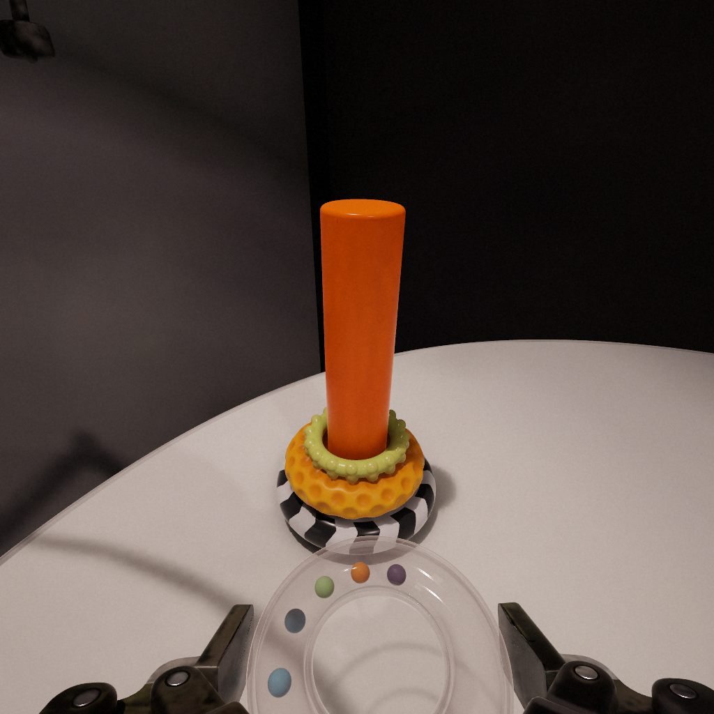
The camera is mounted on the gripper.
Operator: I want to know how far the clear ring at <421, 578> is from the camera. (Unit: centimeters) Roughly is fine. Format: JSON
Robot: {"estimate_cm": 15}
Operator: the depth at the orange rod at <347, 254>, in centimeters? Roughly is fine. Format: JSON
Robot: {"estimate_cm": 19}
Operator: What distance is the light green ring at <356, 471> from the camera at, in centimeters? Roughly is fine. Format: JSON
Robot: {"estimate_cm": 23}
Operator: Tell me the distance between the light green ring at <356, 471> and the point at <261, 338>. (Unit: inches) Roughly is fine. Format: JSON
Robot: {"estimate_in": 62}
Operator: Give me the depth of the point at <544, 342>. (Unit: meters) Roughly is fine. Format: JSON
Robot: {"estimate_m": 0.49}
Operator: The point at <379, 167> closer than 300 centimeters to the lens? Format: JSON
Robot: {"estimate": true}
